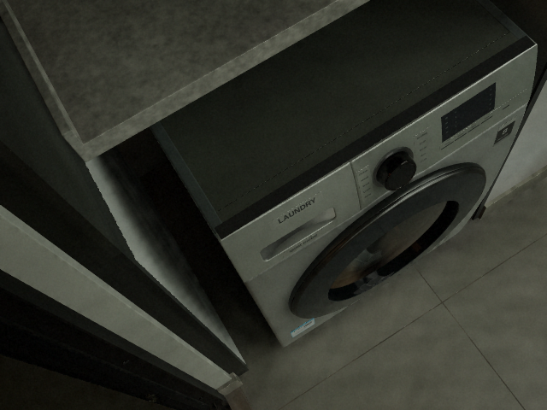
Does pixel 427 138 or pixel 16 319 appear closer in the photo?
pixel 16 319

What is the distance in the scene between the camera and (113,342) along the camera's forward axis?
828 millimetres

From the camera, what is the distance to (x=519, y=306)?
157.8cm

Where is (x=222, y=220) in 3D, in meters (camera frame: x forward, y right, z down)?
(0.865, -0.076, 0.024)

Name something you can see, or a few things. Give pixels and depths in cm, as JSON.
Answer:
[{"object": "washing machine", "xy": [419, 218], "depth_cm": 117.9}, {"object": "washer programme knob", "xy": [392, 180], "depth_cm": 91.6}, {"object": "washer soap drawer", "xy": [264, 239], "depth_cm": 89.5}]

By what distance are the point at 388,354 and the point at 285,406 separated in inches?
12.18

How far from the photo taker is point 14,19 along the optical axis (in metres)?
0.897

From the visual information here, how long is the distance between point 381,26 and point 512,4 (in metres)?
0.258

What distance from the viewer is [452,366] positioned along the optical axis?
1.535 m

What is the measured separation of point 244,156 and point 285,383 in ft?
2.859

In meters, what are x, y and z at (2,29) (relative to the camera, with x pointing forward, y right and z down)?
(0.850, -0.398, -0.258)

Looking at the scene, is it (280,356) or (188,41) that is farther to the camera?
(280,356)

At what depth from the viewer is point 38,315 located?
670 mm

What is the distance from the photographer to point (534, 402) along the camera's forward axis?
1.476 meters

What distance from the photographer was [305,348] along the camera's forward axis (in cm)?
160.2

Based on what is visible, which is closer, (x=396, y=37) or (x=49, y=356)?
(x=49, y=356)

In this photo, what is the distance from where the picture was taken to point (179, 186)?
1860 mm

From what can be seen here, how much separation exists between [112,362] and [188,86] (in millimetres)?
447
